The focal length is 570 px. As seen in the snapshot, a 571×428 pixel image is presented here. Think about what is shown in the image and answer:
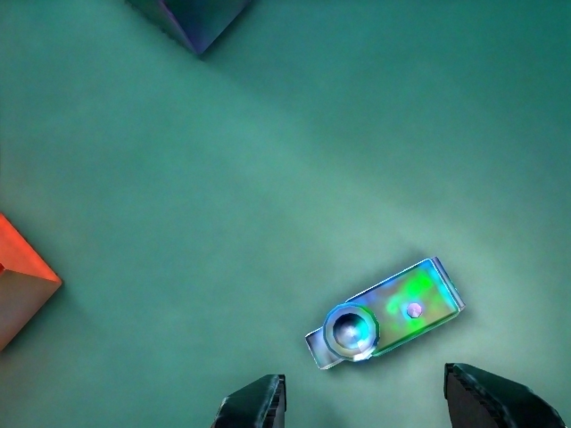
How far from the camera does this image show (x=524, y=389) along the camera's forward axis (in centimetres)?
7.9

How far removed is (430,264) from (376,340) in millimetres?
20

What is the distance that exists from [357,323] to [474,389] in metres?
0.037

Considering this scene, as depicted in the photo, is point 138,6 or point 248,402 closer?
point 248,402

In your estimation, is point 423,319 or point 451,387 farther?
point 423,319

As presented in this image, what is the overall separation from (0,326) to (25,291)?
11 mm

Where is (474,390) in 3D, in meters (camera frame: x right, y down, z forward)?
(0.028, 0.026, 0.083)

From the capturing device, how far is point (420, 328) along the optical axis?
0.116m

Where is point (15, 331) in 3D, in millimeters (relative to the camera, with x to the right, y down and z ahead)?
(-67, 29, 141)

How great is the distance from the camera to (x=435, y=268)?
11.9 cm

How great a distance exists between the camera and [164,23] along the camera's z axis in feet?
0.481

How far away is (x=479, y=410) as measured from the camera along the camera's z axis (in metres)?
0.077

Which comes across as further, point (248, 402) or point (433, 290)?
point (433, 290)

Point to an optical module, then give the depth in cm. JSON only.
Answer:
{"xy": [378, 310], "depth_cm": 11.9}

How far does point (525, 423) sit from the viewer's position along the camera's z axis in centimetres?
6.8

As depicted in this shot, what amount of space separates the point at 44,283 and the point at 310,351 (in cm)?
6.7

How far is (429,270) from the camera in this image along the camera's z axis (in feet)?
0.388

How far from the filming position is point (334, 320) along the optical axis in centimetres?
11.8
